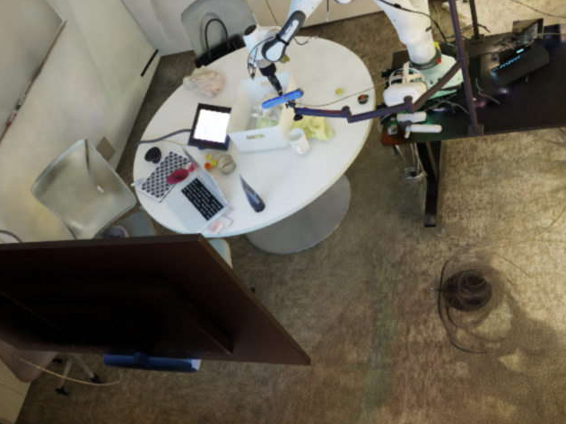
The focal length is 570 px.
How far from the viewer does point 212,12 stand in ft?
11.865

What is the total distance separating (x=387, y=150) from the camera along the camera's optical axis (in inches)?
138.63

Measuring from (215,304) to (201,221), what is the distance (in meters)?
1.271

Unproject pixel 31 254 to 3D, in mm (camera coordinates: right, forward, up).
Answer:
(-625, 1425, -105)

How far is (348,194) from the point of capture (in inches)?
134.61

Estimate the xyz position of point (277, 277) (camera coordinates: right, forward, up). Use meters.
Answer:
(-0.031, 3.275, -0.375)

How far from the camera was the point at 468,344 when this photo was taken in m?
2.644

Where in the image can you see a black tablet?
(210, 117)

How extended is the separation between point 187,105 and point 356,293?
1446 millimetres

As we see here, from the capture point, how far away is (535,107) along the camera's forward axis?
234.8 centimetres

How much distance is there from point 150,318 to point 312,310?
1613 millimetres

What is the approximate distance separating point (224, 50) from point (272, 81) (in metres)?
1.081

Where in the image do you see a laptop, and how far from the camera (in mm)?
(199, 194), 2818 mm

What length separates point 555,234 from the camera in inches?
110.05

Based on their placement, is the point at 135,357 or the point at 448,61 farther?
the point at 448,61

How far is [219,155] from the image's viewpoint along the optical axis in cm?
295.7

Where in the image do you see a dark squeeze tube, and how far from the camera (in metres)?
[254, 197], 2.542 metres

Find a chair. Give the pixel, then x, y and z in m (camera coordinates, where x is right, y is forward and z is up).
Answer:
(94, 188), at (-1.076, 3.271, 0.133)

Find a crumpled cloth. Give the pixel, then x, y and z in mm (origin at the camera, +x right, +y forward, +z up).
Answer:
(205, 82), at (-443, 3285, 746)

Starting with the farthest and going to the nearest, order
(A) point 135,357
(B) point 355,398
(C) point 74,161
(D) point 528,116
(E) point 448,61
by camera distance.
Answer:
(C) point 74,161 → (B) point 355,398 → (E) point 448,61 → (D) point 528,116 → (A) point 135,357

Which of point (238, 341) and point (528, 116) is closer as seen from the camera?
point (238, 341)

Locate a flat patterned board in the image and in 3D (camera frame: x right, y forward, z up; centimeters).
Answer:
[160,174], at (-65.3, 304.0, 20.0)

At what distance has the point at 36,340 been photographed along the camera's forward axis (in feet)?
6.362
